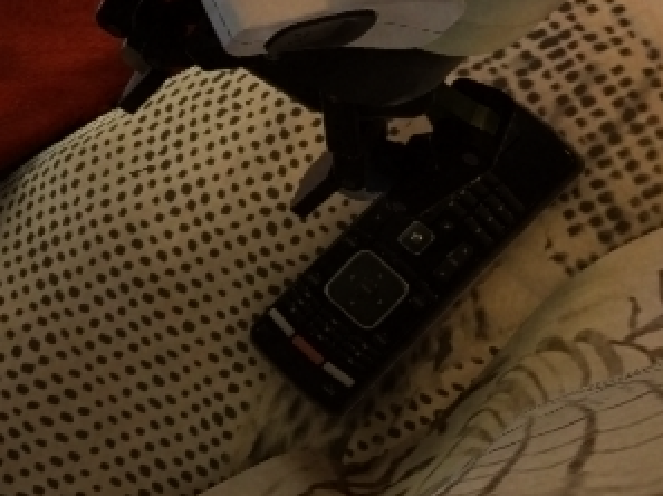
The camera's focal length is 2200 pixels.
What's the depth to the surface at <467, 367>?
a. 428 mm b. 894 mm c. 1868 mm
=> b.
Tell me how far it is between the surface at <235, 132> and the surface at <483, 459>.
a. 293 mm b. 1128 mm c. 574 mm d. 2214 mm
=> a.
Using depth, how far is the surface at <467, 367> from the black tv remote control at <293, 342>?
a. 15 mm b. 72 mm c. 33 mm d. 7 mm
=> b.
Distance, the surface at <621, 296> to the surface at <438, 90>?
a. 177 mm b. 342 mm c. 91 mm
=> a.
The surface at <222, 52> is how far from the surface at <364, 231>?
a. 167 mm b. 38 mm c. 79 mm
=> a.
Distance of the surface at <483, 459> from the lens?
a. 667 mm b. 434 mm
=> a.
